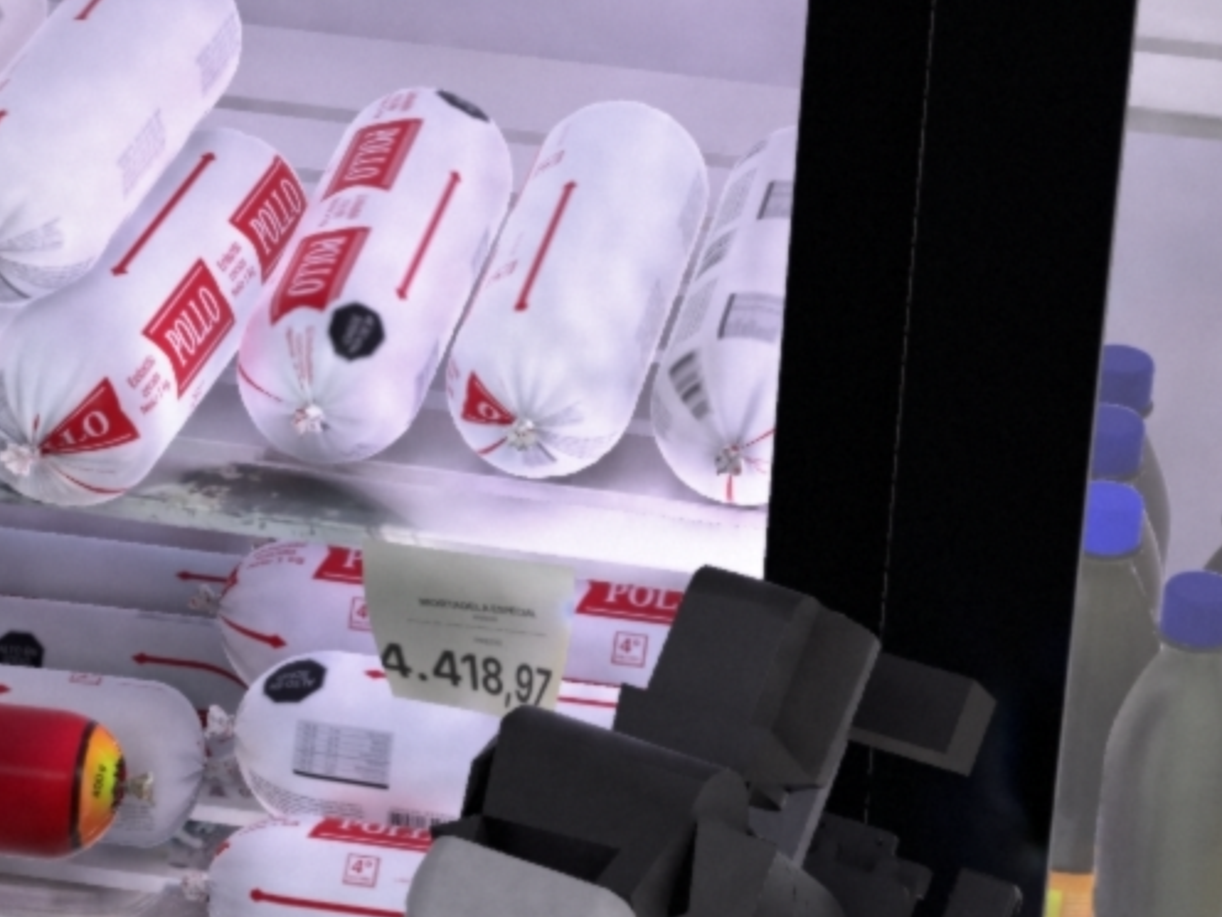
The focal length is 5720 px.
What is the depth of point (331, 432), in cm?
218.3
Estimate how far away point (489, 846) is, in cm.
163.9
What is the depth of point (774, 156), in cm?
231.3
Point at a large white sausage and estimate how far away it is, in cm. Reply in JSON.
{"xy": [380, 237], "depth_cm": 222.7}
